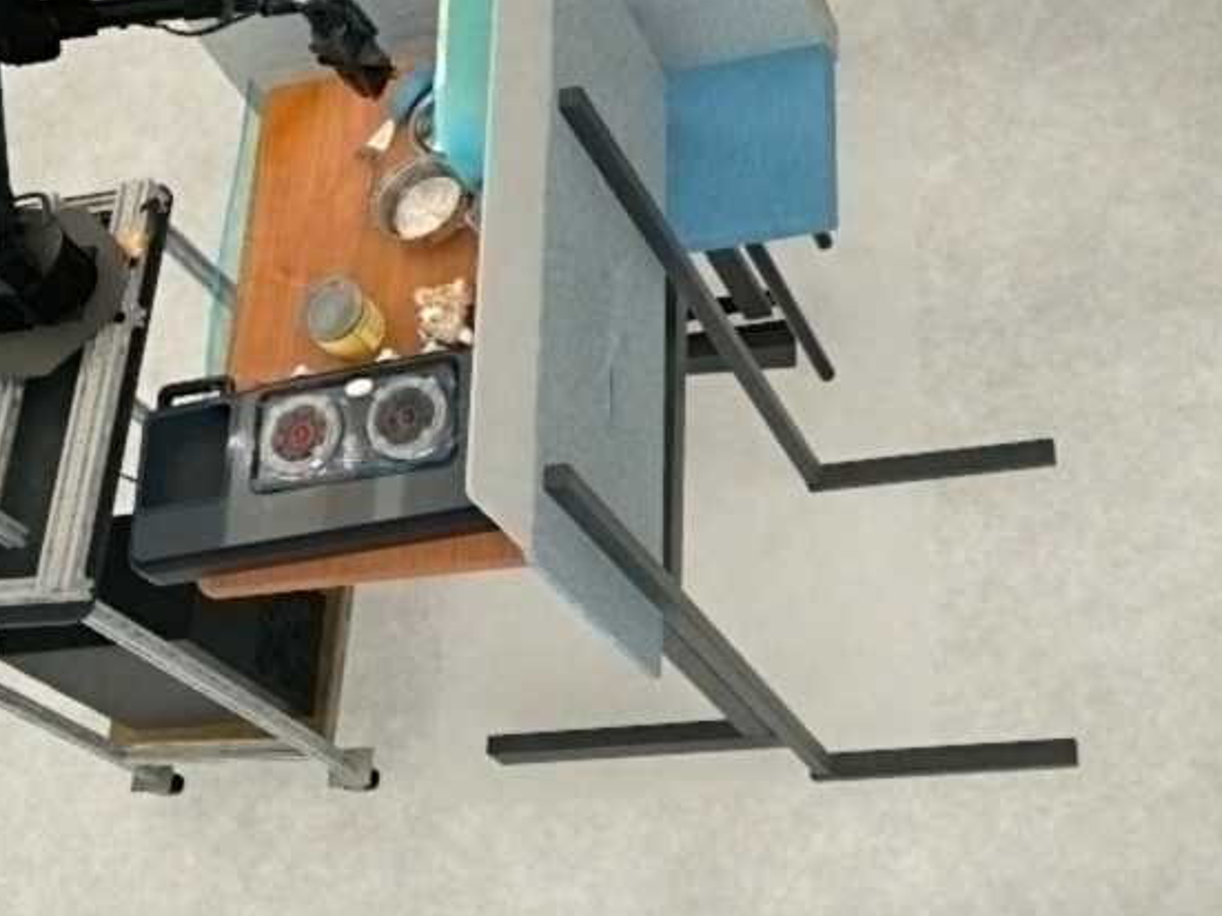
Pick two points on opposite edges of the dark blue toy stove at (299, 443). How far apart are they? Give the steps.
Physical span ~ 18.5 cm
Endpoints: (290, 377), (317, 560)
Span in the image = sqrt((317 - 290)**2 + (560 - 377)**2) = 185 px
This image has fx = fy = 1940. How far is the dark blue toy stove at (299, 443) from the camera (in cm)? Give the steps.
Distance = focal length * physical span / span in the image = 1940 * 18.5 / 185 = 194.0 cm
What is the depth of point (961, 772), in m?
2.209
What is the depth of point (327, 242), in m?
1.998
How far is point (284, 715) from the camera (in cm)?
227.0
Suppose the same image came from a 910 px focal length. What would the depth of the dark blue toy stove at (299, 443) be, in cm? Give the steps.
Distance = focal length * physical span / span in the image = 910 * 18.5 / 185 = 91.0 cm
